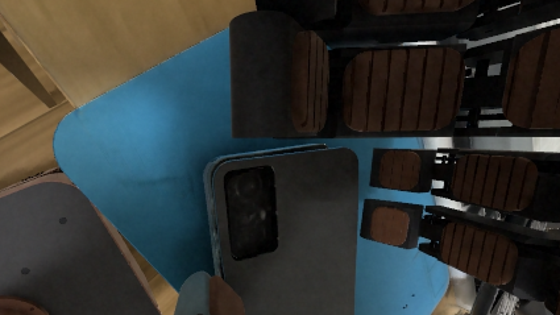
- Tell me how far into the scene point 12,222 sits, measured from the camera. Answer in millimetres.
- 378 millimetres
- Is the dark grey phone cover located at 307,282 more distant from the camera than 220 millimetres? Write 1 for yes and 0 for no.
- 0
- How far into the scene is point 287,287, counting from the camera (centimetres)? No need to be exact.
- 12 centimetres
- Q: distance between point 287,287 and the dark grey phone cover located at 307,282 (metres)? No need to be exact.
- 0.01 metres
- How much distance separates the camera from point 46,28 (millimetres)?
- 78 millimetres
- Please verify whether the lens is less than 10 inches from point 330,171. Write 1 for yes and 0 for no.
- 1
